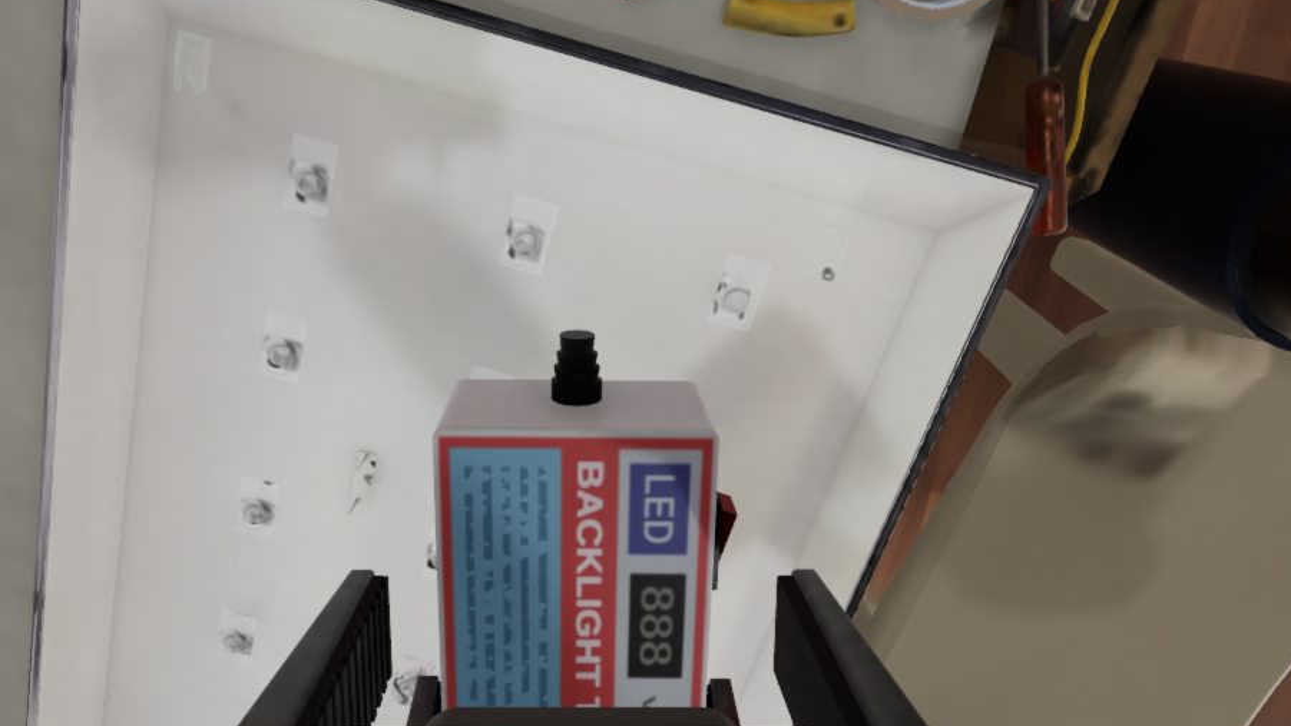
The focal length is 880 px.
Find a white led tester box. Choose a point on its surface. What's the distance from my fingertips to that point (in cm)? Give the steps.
Where the fingertips would meet: pixel (583, 592), depth ~ 18.0 cm
White led tester box: pixel (523, 483), depth ~ 17.3 cm
Ahead = object depth - fingertip depth = 17.3 - 18.0 = -0.7 cm
Right of the fingertips ~ -1.2 cm
Down from the fingertips ~ -2.4 cm
Distance = sqrt(ahead**2 + right**2 + down**2) = sqrt((-0.7)**2 + (-1.2)**2 + (-2.4)**2) = 2.8 cm
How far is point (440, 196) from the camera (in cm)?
50.4
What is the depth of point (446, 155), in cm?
49.6
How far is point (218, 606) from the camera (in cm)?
61.2
